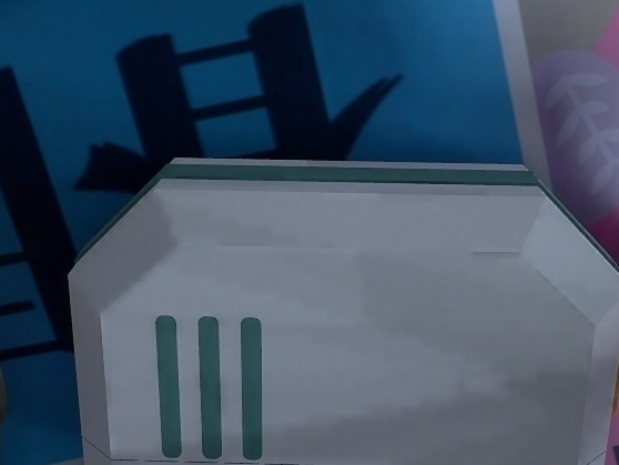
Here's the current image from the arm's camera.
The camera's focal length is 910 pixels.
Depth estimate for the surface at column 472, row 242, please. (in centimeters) It's roughly 9.2 cm from the lens.
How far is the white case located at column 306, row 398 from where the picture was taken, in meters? The camera is 0.098 m from the white case located at column 306, row 398.
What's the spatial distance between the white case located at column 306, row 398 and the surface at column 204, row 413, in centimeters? Just about 1.1 cm.
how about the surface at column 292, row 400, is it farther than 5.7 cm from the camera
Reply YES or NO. YES
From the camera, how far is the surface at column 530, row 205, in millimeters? Estimated at 94 mm.
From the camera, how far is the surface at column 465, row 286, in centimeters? 9.3 cm from the camera.
